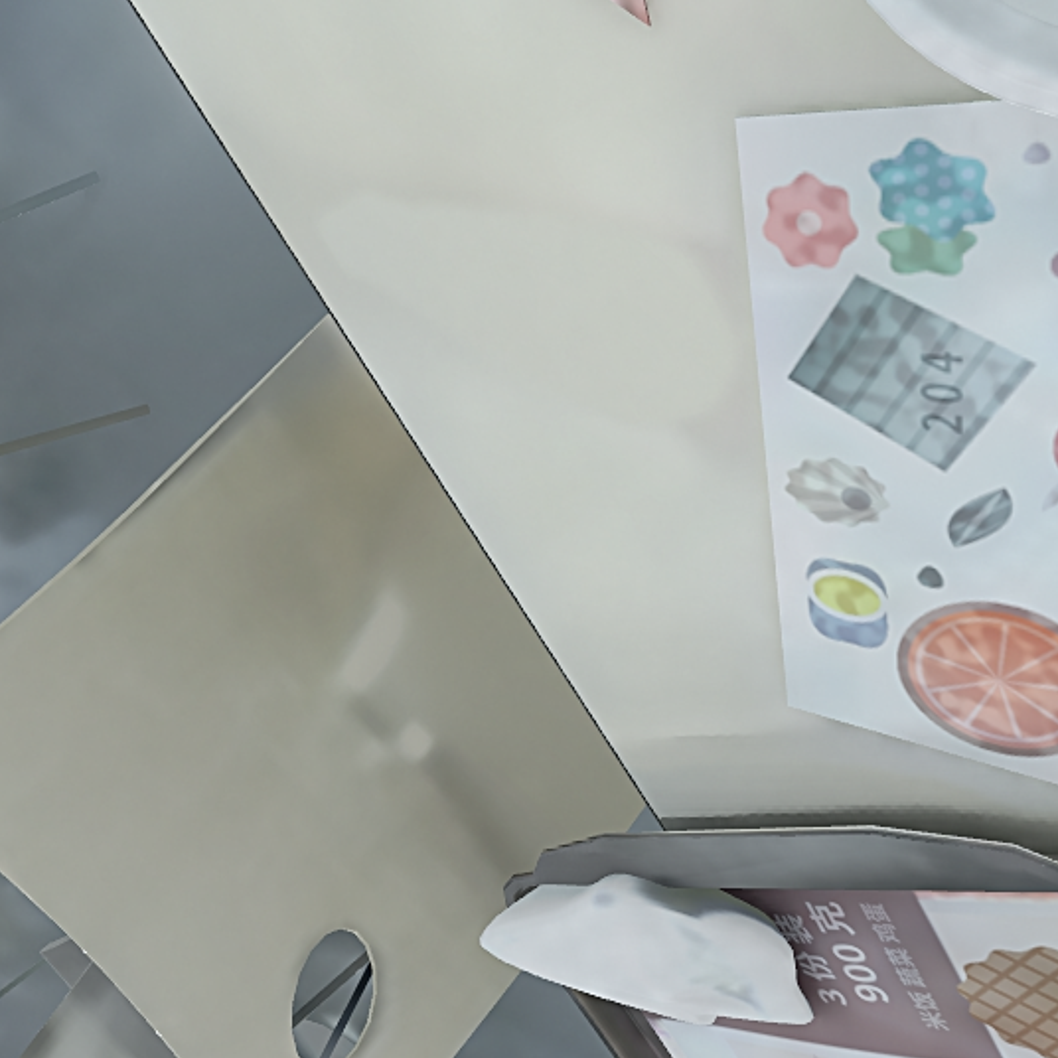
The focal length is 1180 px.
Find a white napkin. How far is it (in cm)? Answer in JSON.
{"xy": [719, 958], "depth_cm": 44.9}
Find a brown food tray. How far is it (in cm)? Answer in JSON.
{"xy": [747, 867], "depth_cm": 42.4}
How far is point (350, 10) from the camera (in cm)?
34.7
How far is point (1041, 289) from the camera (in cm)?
28.3
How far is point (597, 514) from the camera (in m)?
0.402
